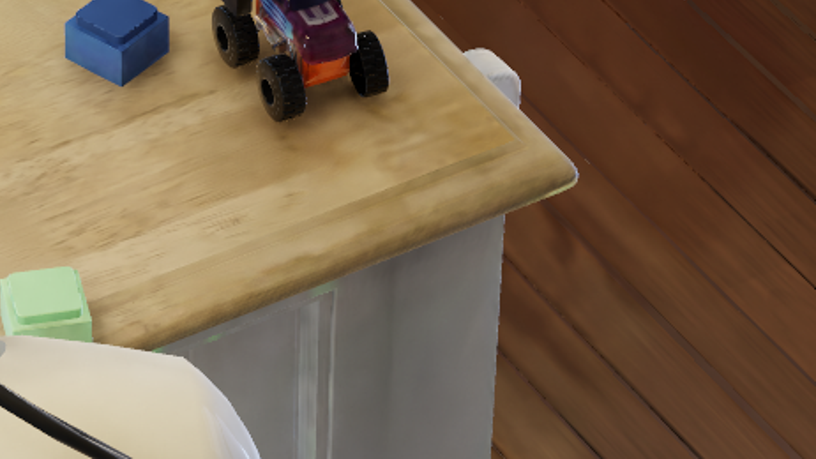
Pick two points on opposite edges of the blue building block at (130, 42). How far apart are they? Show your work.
Physical span ≈ 4.3 cm
Endpoints: (75, 15), (161, 58)
Span in the image = √((161 − 75)² + (58 − 15)²) = 96 px
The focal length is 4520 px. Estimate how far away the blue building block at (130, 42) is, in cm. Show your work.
Depth = focal length × physical span ÷ span in the image = 4520 × 4.3 ÷ 96 = 202.5 cm
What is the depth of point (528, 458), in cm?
305.5
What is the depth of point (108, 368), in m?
1.208
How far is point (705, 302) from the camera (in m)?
3.182
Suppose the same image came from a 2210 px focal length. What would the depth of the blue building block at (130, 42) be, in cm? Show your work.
Depth = focal length × physical span ÷ span in the image = 2210 × 4.3 ÷ 96 = 99.0 cm
